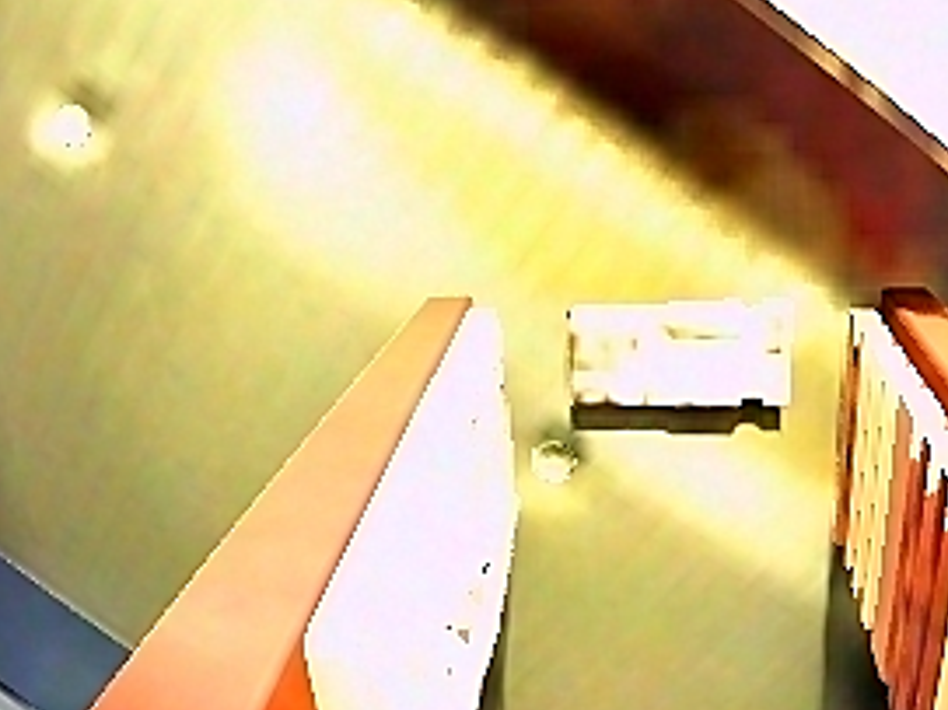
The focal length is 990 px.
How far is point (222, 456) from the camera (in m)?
0.083
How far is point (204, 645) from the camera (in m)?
0.035
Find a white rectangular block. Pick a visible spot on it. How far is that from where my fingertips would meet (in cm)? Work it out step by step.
Where the fingertips would meet: pixel (679, 423), depth ≈ 8.0 cm
White rectangular block: pixel (659, 358), depth ≈ 7.5 cm
Ahead = object depth − fingertip depth = 7.5 − 8.0 = -0.5 cm
Right of the fingertips ≈ -0.2 cm
Down from the fingertips ≈ -0.5 cm
Total distance = √(ahead² + right² + down²) = √((-0.5)² + (-0.2)² + (-0.5)²) = 0.7 cm
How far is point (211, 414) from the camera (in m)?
0.082
